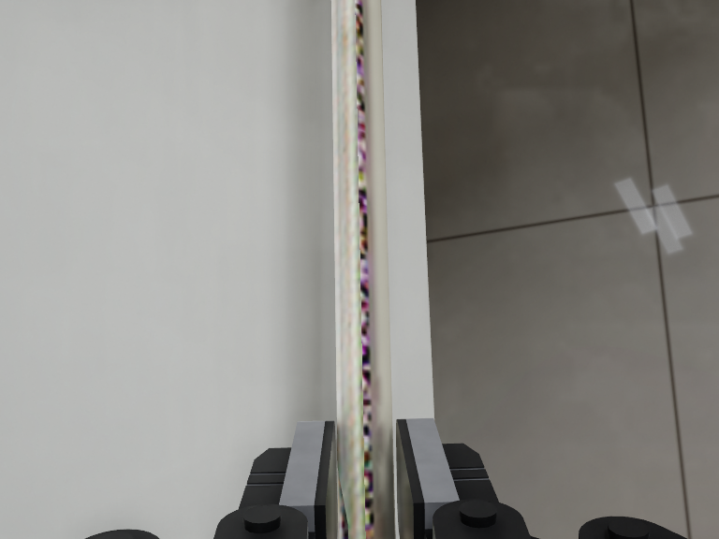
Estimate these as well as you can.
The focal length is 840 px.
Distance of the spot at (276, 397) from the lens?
0.181 m
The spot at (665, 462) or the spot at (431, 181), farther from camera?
the spot at (431, 181)
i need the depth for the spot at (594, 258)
0.925 m
